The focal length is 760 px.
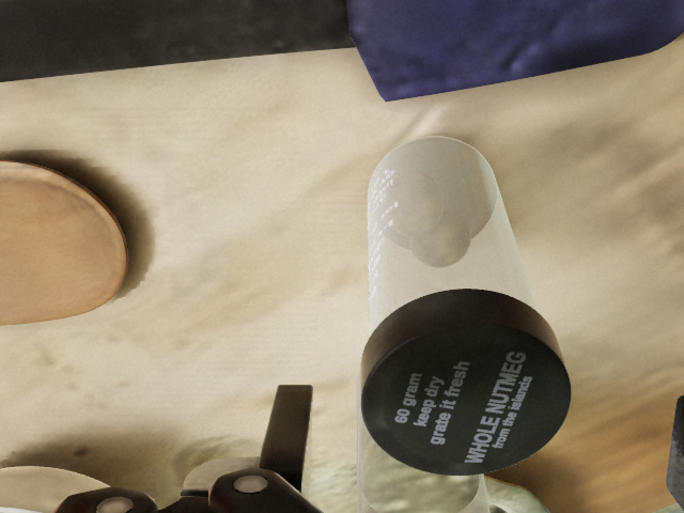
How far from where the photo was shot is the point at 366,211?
10.81 inches

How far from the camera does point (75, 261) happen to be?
28.1 cm

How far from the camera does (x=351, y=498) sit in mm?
363

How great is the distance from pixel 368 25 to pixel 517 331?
4.26 inches

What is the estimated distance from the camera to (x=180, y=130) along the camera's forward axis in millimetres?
258

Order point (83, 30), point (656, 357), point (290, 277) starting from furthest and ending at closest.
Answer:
point (656, 357) → point (290, 277) → point (83, 30)

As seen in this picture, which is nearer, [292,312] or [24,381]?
[292,312]

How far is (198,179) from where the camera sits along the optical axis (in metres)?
0.268

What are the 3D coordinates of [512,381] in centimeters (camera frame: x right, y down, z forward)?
(3.9, 2.9, 17.6)

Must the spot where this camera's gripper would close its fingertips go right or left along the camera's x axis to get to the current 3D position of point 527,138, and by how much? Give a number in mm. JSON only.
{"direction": "right", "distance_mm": 32}

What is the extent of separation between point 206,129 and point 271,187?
0.030m

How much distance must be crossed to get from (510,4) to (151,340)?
0.188 m

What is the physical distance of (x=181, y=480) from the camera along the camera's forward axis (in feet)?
1.171

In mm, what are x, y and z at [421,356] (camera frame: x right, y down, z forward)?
(18, 23, 172)

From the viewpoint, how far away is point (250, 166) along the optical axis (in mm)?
265

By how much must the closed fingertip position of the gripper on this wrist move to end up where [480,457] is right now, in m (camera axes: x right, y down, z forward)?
(0.004, 0.016, 0.024)

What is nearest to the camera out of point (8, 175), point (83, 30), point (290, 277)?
point (83, 30)

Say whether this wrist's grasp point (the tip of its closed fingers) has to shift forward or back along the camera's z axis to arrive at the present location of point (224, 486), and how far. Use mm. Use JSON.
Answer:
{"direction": "back", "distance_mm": 56}

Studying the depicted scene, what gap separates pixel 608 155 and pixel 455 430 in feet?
0.414

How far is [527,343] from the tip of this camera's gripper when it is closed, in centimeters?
1.9

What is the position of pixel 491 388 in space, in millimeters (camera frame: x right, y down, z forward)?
(35, 31, 177)

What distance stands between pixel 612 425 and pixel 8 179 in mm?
265

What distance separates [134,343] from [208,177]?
0.280ft

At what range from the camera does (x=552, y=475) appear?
353 millimetres

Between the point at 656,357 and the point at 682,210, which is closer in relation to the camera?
the point at 682,210

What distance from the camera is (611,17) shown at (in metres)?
0.228

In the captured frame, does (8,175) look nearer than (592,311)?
Yes
